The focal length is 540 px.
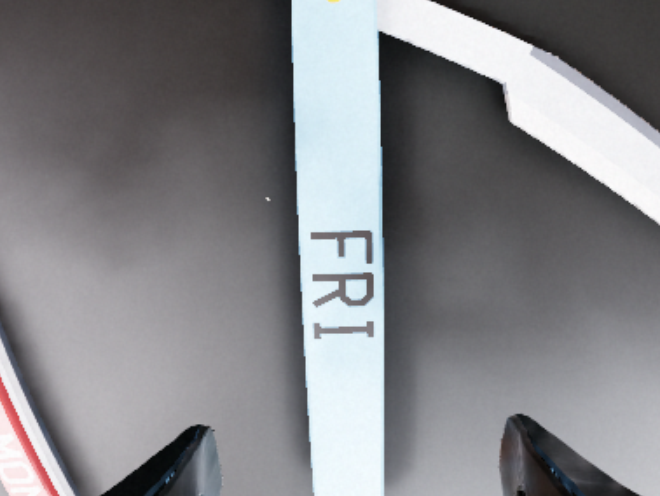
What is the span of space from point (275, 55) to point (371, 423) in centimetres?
9.0

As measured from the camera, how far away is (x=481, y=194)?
0.123 m

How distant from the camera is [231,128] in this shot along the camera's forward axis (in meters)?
0.122

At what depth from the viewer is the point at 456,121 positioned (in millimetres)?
120

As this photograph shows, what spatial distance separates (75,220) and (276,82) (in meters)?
0.063

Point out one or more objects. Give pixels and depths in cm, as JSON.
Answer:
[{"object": "fri razor", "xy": [339, 259], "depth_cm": 11.6}, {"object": "mon razor", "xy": [37, 488], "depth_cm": 13.5}]

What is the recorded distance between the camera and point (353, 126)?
0.361 feet

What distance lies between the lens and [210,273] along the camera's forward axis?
130 millimetres

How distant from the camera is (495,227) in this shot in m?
0.124

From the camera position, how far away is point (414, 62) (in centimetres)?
11.7

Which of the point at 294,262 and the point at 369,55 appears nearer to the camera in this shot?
the point at 369,55

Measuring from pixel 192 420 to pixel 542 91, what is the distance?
4.80 inches

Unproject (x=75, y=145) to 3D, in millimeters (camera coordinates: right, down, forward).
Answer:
(-65, -26, 125)

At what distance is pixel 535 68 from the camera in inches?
4.36

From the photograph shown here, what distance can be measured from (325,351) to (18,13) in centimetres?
12.0

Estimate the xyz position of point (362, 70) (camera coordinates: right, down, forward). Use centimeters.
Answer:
(0.7, -3.7, 10.8)

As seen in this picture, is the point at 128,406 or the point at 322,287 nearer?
the point at 322,287
